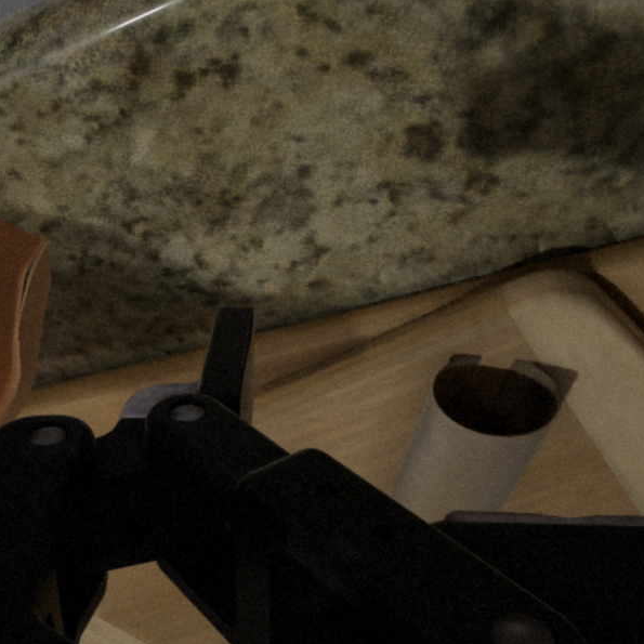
Operator: nearer the camera? the brown cardboard container @ [439, 471] or pixel [626, 44]
Robot: Pixel [626, 44]
Operator: Under 400 mm from the camera, pixel [627, 240]?
Robot: Yes
Operator: How much larger is the depth of pixel [175, 342] than that of pixel [407, 126]?
Robot: 73 mm
Operator: quick check: pixel [314, 64] or pixel [285, 405] closer to cam?
Robot: Pixel [314, 64]
Operator: What is the Euclidean distance between pixel [264, 97] and pixel [285, 405]?
Robot: 122 mm
Operator: Camera-to-pixel [264, 97] range?
Robot: 258 mm
Operator: How far is it from pixel [314, 64] over to the brown cardboard container @ [439, 471]?
Robot: 147 mm
Operator: how far is it pixel [626, 44] to pixel [627, 240]
Robot: 81 mm
